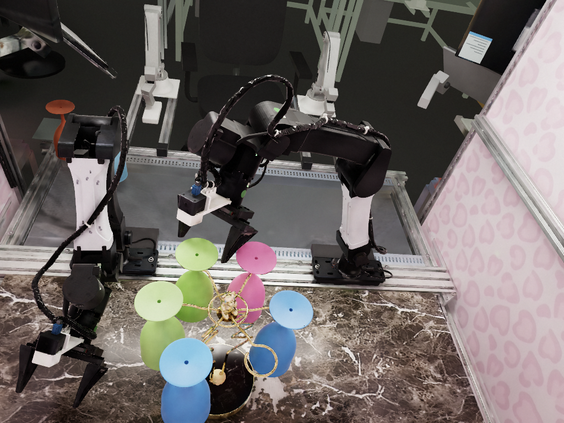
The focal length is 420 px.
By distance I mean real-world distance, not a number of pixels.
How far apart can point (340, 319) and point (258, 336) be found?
1.175 feet

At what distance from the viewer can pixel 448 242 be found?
1.26 m

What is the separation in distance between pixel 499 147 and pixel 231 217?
70.5 cm

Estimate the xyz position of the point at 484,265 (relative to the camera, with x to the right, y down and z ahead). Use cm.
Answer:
(52.8, 14.1, 109.3)

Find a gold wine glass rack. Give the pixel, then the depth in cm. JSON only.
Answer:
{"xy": [237, 380], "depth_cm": 88.8}

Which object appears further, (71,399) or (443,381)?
(443,381)

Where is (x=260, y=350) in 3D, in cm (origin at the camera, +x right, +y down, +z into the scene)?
(-3.8, 24.8, 74.8)

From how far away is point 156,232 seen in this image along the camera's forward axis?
113.4 centimetres

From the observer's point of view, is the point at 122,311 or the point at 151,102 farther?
the point at 151,102

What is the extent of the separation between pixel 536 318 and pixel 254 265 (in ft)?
2.09

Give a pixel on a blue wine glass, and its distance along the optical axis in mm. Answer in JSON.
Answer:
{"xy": [299, 310], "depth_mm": 701}

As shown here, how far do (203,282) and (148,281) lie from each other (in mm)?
315

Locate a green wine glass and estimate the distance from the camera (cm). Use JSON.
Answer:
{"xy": [150, 298], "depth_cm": 67.1}

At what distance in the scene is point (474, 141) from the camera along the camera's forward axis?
1.17 m

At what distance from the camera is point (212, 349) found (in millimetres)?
762

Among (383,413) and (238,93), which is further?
(383,413)

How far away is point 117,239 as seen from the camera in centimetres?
92.9

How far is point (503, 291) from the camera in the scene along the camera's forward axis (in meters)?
1.02

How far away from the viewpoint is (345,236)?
39.96 inches

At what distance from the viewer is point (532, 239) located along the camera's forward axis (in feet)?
3.08
